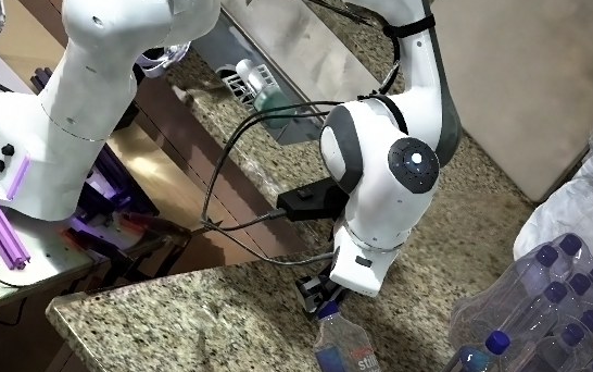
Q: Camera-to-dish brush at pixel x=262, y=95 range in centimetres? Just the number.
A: 364
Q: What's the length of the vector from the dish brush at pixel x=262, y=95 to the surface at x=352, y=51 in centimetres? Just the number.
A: 35
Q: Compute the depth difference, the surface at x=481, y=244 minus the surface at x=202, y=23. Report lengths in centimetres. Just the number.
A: 57
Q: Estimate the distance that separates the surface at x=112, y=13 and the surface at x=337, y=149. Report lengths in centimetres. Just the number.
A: 35
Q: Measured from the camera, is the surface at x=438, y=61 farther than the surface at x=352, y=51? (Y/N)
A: N
